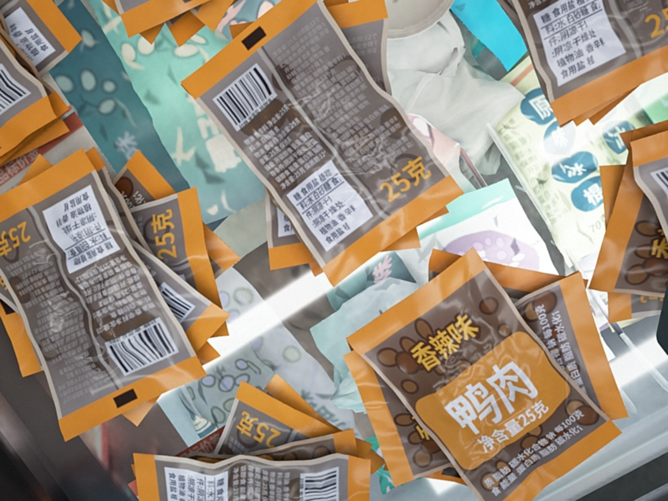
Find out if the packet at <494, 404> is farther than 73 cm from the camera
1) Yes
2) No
2
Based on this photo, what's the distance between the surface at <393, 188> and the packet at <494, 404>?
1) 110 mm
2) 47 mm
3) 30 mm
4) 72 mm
1
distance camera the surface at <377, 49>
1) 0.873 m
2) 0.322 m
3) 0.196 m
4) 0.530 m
2
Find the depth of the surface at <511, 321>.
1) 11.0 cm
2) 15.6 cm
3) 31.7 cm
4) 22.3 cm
3
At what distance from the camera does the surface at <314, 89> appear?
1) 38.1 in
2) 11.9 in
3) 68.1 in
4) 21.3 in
2
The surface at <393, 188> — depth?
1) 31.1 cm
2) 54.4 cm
1
